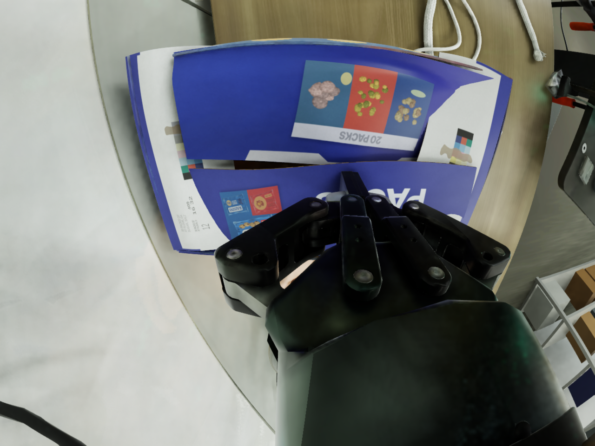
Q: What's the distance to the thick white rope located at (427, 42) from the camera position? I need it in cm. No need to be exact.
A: 29
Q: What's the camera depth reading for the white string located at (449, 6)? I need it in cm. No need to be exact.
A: 25
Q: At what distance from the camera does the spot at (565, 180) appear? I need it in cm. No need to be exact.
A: 30
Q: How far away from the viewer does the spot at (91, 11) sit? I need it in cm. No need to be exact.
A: 10
